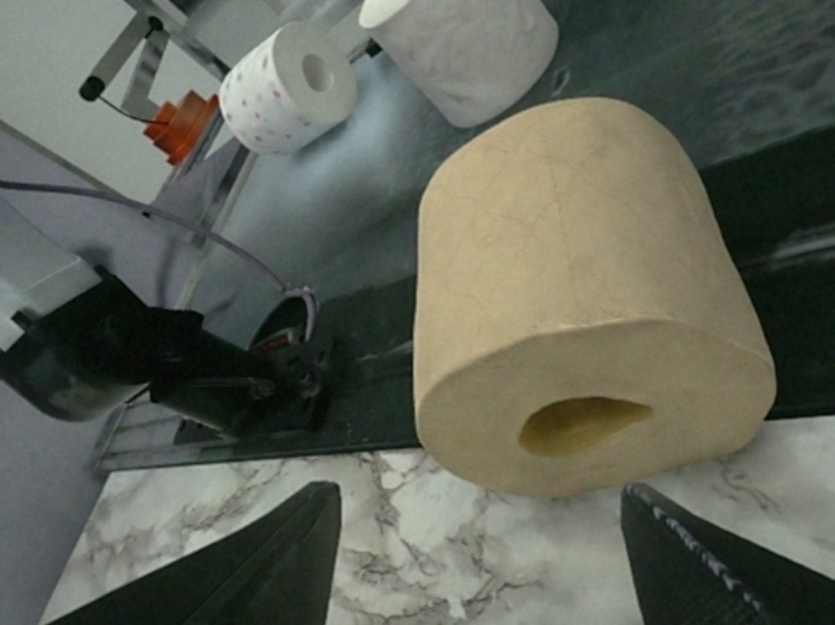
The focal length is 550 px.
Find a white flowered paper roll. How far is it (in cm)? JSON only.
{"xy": [308, 68], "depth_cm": 62.3}
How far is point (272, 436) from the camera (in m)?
0.388
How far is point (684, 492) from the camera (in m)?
0.200
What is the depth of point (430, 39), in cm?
37.0
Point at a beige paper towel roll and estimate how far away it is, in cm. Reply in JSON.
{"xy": [587, 380], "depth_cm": 15.8}
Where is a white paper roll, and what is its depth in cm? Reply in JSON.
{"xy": [456, 40], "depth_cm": 37.2}
